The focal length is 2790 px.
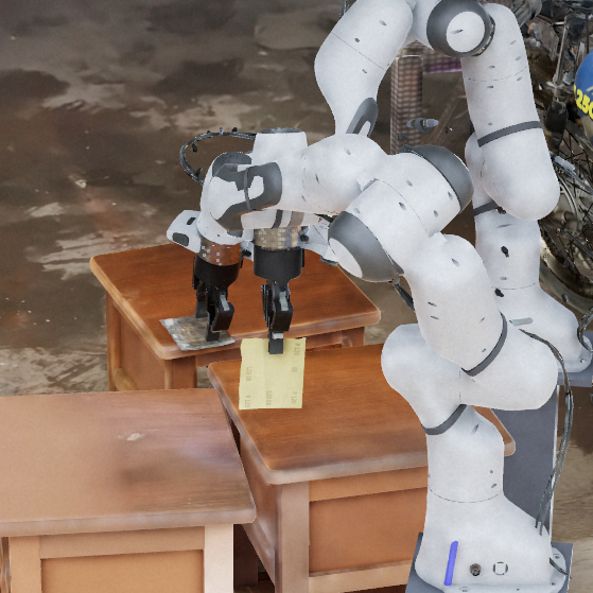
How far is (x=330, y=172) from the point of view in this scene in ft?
12.51

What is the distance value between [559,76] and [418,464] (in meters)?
1.38

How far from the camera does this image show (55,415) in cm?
442.8

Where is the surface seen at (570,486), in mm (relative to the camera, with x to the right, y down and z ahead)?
(516, 358, 5249)

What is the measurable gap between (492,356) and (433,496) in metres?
0.28

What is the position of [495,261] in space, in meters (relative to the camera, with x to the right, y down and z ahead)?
(0.338, -0.059, 4.730)

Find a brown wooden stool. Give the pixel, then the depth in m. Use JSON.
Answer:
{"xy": [131, 482], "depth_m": 4.246}

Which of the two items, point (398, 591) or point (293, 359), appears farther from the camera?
point (398, 591)

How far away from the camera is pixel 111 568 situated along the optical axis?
4.22 m

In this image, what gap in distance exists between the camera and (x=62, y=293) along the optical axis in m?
6.05

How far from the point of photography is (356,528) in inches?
172.92

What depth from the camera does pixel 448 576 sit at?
13.398ft

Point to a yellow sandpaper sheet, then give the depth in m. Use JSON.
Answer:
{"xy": [284, 387], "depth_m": 4.359}

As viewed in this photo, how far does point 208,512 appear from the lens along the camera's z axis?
417.1 centimetres

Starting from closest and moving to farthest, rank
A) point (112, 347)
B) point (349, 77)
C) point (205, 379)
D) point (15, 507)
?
point (15, 507) → point (349, 77) → point (112, 347) → point (205, 379)

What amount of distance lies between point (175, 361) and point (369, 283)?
143.7 cm

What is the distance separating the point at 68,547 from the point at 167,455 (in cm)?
24.2

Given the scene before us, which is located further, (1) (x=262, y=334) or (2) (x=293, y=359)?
(1) (x=262, y=334)

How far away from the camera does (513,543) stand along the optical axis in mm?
4073
